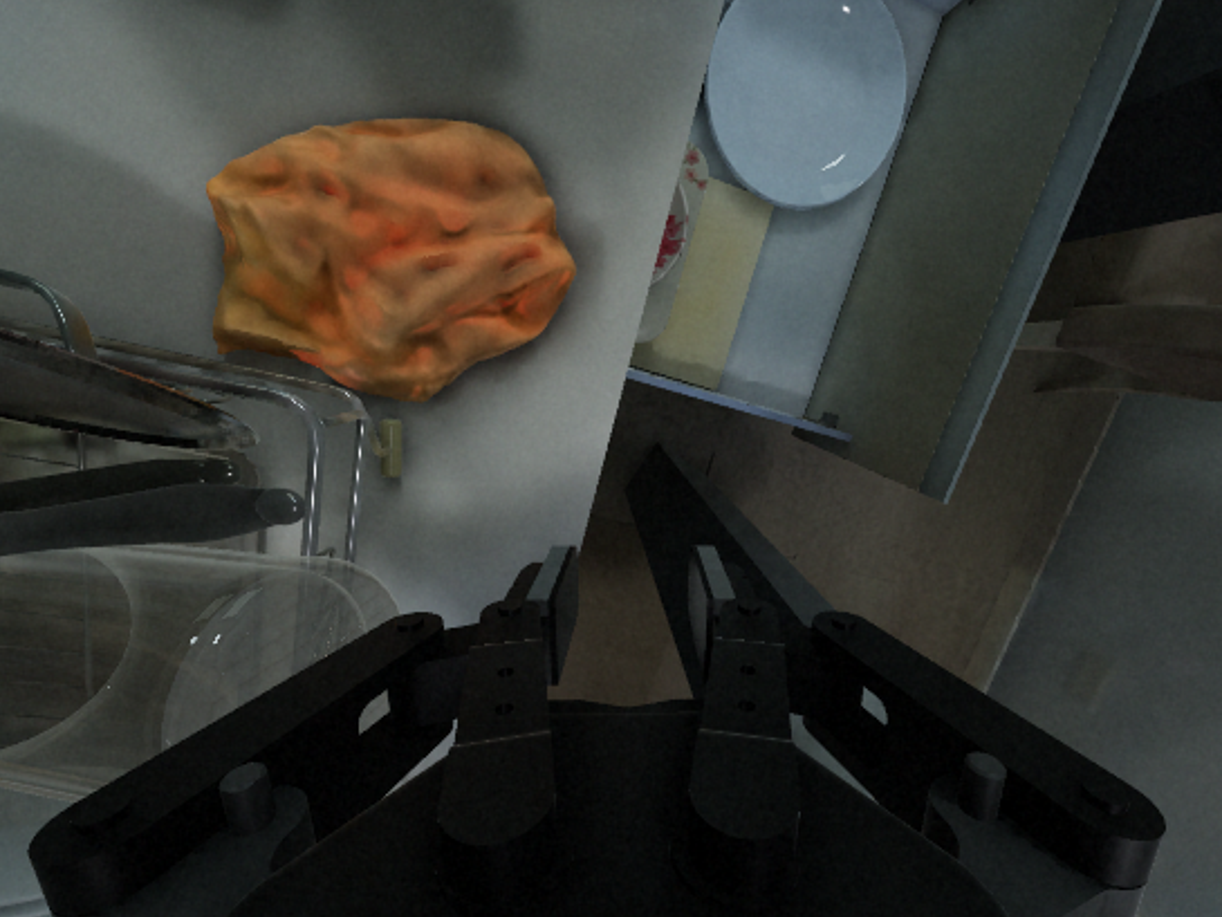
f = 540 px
Q1. Looking at the orange cloth, how wide is it? Tell me briefly.
A1. The orange cloth: about 7.7 inches.

Q2. In the actual world, the metal pot lid @ 54,377 is how far from the wire basket @ 180,382? Tell me briefly.
A2. It's about 2.4 inches.

Q3. Which object, the orange cloth or the metal pot lid @ 54,377, has more distance to the camera? Tell me briefly.
A3. Farther: the orange cloth

Q4. Give me the range from the camera to the pan. Tell me briefly.
A4. Approximately 7.3 inches.

